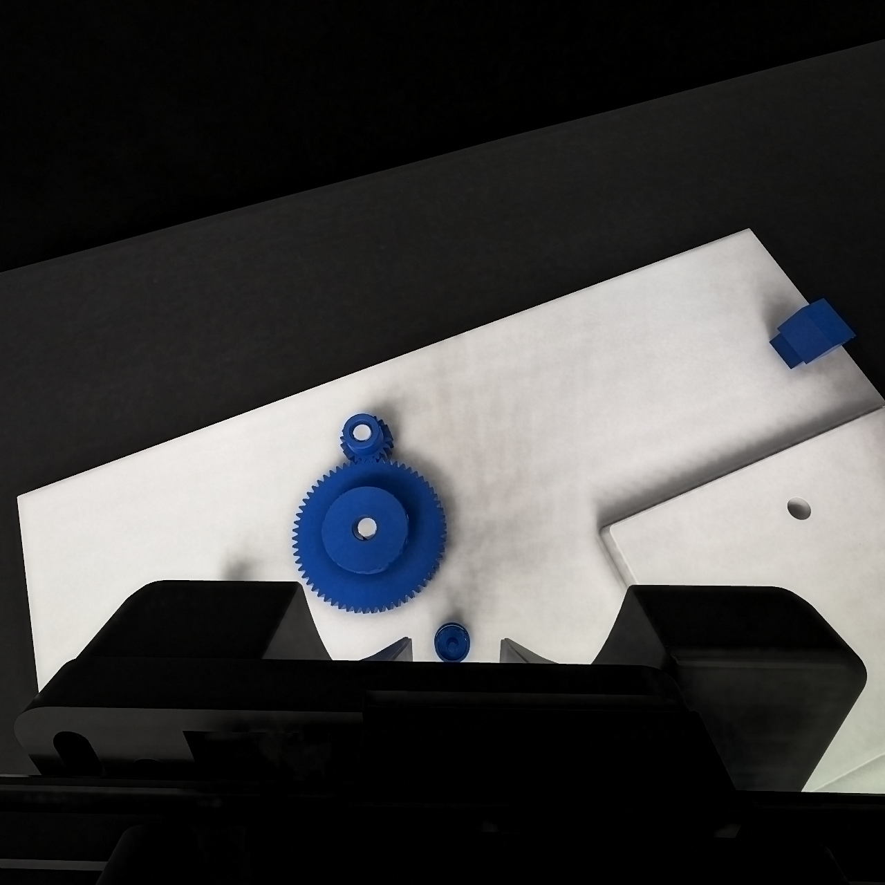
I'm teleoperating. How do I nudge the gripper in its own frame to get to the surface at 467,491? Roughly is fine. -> 1 cm to the right, 2 cm up, 6 cm forward
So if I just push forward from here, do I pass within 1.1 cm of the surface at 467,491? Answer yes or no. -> no
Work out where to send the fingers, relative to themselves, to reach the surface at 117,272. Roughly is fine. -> 19 cm to the left, 10 cm up, 15 cm forward
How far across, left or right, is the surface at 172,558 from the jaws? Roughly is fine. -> 12 cm to the left
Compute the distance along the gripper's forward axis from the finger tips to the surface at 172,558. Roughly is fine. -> 4 cm
